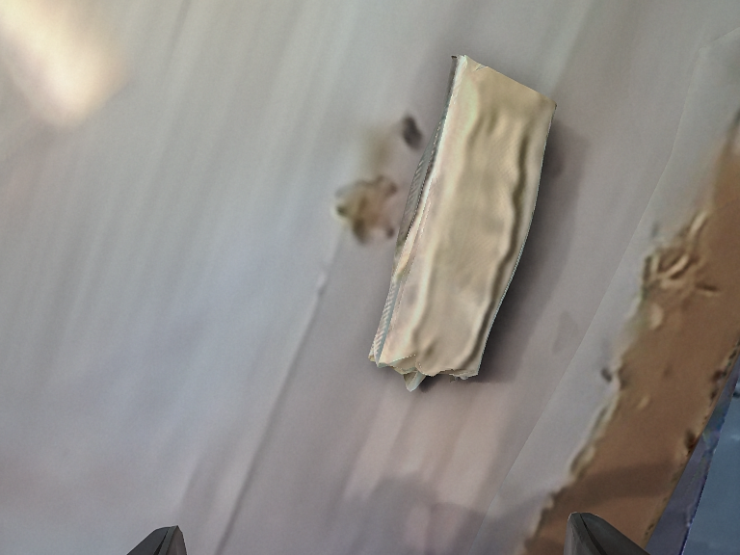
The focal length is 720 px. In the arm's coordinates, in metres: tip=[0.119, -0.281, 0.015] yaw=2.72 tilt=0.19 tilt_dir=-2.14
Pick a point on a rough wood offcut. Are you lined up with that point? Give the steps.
Rough wood offcut: at (463, 295)
Going straight down, the gripper lands at: (356, 403)
Gap right in the image ≈ 0.019 m
Gap up in the image ≈ 0.025 m
Image right, in the arm's axes = (cos(yaw), sin(yaw)) = (cos(2.72), sin(2.72)) = (-0.912, 0.409)
Image up, in the arm's axes = (-sin(yaw), cos(yaw)) = (-0.409, -0.912)
Move = gap right × image right + gap up × image up = 0.019 × (-0.912, 0.409) + 0.025 × (-0.409, -0.912) = (-0.028, -0.015) m
Target = tip + move = (0.119, -0.281) + (-0.028, -0.015) = (0.091, -0.296) m
Length of the move = √((-0.028)² + (-0.015)²) = 0.032 m
Lined up (within 0.02 m)? 0.032 ≥ 0.02, so no
